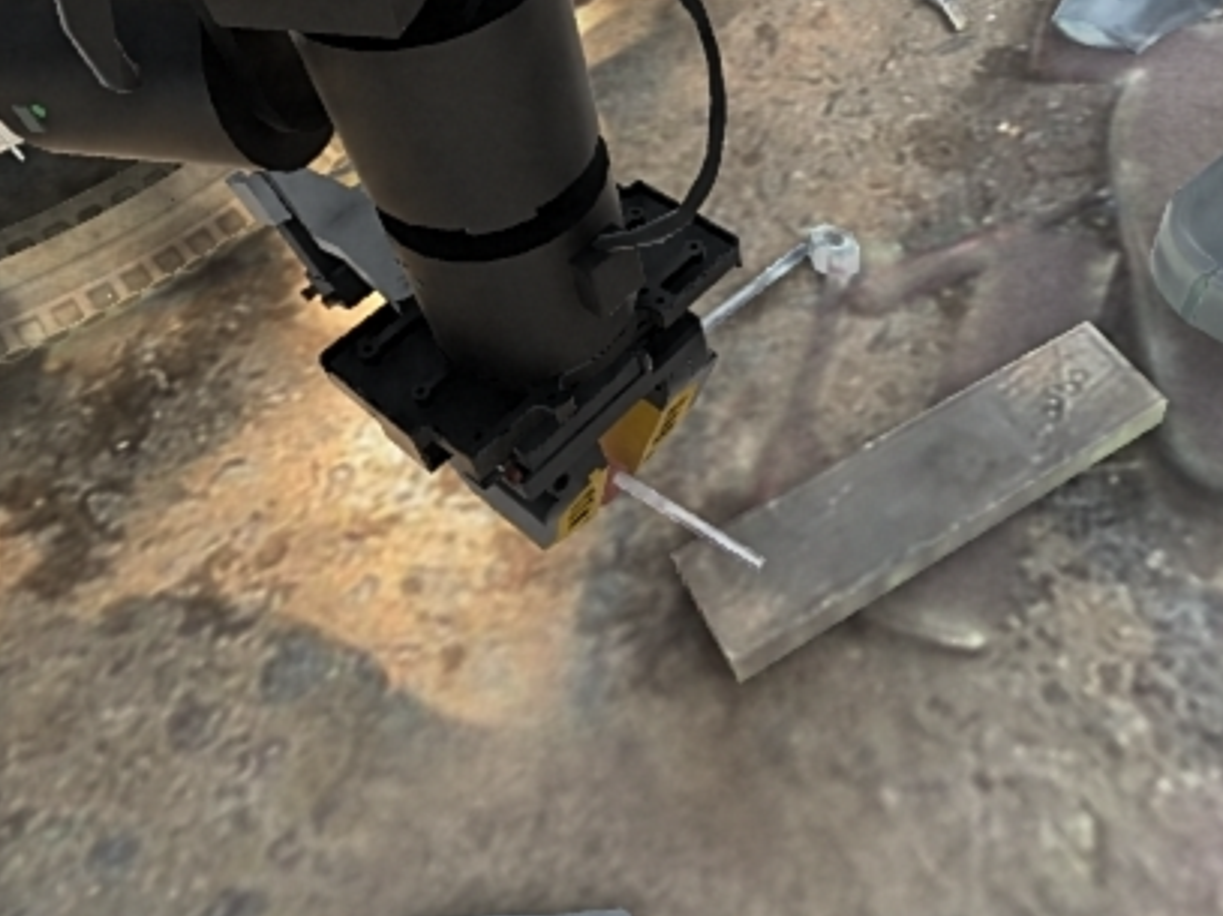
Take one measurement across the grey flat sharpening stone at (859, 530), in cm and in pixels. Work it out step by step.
True size ≈ 19.2 cm
Edge pixels: (703, 618), (1141, 372)
Apparent size = √((1141 - 703)² + (618 - 372)²) = 502 px
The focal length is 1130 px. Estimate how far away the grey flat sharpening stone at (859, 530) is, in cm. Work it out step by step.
Distance from the camera = focal length · true size / apparent size = 1130 · 19.2 / 502 = 43.2 cm
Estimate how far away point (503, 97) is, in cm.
22.4
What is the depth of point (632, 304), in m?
0.30
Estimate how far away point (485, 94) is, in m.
0.22
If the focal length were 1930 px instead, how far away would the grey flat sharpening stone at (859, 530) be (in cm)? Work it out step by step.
Distance from the camera = focal length · true size / apparent size = 1930 · 19.2 / 502 = 73.8 cm
